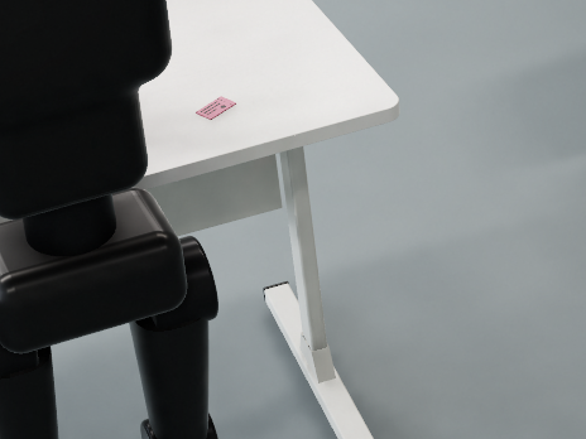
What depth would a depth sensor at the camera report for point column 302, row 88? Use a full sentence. From the viewpoint of this photo, point column 302, row 88 is 9.8 ft away.
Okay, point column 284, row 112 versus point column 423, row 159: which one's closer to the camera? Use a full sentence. Comparing point column 284, row 112 and point column 423, row 159, the smaller distance from the camera belongs to point column 284, row 112.
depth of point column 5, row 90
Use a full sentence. The estimated depth of point column 5, row 90 from the camera is 7.7 ft.
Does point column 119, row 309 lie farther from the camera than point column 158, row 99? no
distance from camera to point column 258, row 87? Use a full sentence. Looking through the camera, point column 258, row 87 is about 9.9 ft away.
